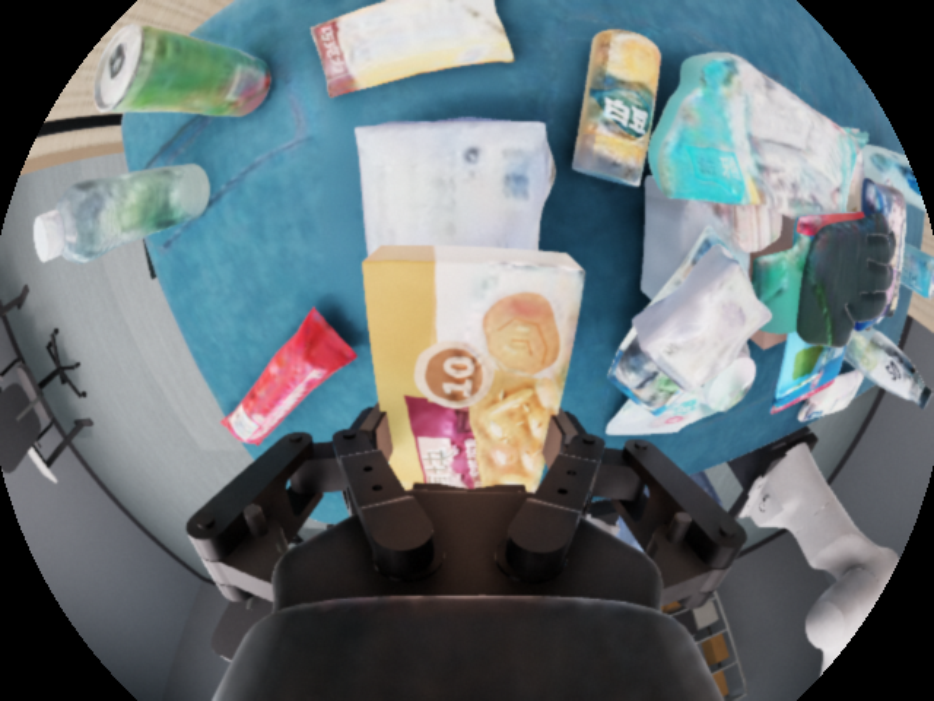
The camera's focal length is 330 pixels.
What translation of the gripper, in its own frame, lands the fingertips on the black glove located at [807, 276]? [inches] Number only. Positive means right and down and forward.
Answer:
[10.4, -3.4, 0.9]
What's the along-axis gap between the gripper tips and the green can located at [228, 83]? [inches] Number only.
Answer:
1.2
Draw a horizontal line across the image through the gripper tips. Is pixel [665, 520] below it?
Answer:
yes
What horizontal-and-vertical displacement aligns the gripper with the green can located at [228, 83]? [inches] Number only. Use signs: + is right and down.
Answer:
[-6.6, -8.5]
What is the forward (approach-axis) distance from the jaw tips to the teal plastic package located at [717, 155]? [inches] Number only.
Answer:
1.1
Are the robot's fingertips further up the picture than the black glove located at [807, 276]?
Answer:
no
